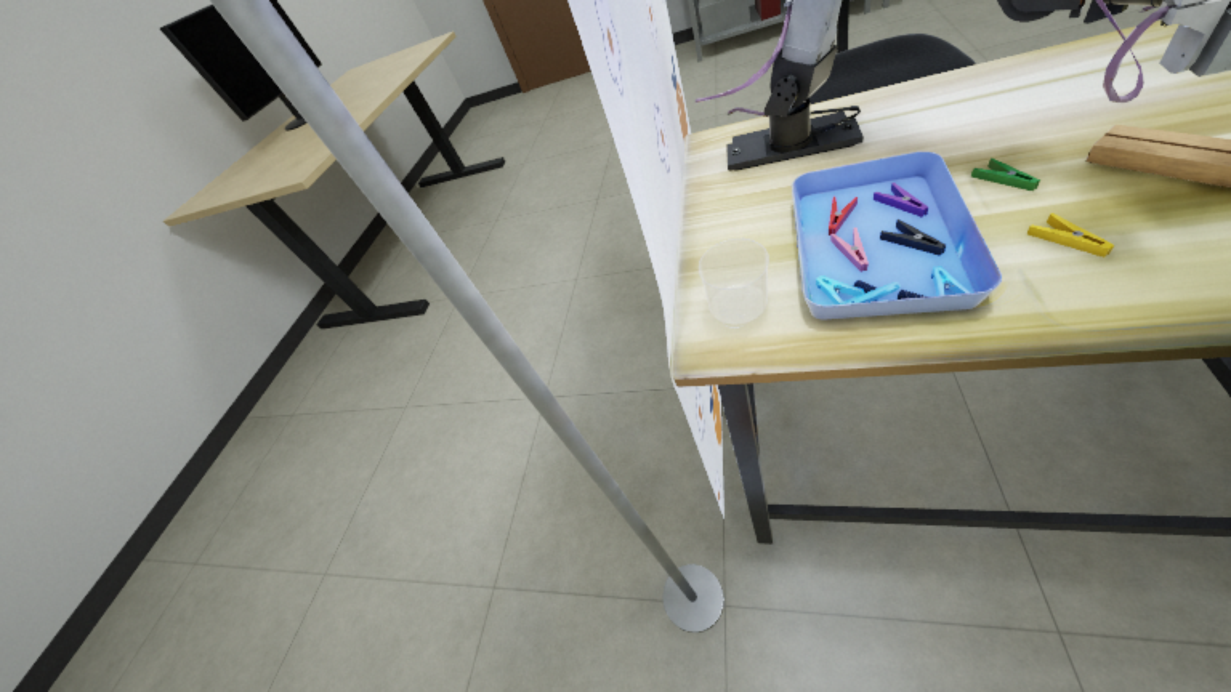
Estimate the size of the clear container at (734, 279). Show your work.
True size ≈ 10.6 cm
Edge pixels: (734, 239), (734, 325)
Apparent size = 325 - 239 = 86 px
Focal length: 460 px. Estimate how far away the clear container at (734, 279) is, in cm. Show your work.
Depth = focal length × true size / apparent size = 460 × 10.6 / 86 = 56.7 cm
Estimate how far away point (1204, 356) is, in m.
0.408
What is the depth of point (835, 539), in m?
1.051
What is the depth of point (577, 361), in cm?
166.0
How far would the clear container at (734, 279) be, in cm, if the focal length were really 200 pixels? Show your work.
Depth = focal length × true size / apparent size = 200 × 10.6 / 86 = 24.7 cm
